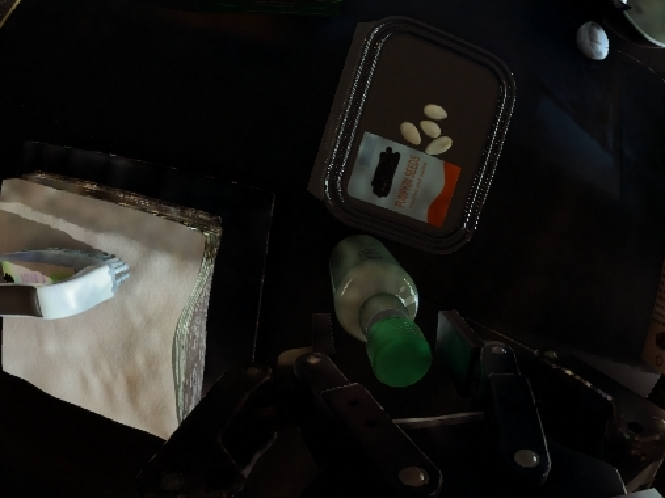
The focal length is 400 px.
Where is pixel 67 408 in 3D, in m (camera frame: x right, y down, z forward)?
(-0.285, 0.171, 0.335)

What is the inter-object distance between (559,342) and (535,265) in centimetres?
9.2

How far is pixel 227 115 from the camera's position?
285 millimetres

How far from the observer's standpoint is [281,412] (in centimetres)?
11.2

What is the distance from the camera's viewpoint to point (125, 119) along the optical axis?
280mm

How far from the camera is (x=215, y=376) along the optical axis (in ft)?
0.948

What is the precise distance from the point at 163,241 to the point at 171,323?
51mm

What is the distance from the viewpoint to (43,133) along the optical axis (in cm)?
27.6

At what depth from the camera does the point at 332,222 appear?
1.008 ft

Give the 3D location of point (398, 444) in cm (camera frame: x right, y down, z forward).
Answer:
(1.4, 4.1, 7.5)

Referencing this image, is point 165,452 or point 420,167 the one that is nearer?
point 165,452

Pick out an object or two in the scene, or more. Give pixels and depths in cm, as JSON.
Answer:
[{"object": "scrub brush", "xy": [32, 281], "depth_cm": 19.6}]

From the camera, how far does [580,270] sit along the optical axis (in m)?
0.328

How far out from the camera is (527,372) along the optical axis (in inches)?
4.63

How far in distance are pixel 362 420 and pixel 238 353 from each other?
21.9 cm

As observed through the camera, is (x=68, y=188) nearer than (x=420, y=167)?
Yes

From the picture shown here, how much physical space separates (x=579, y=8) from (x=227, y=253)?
0.382m
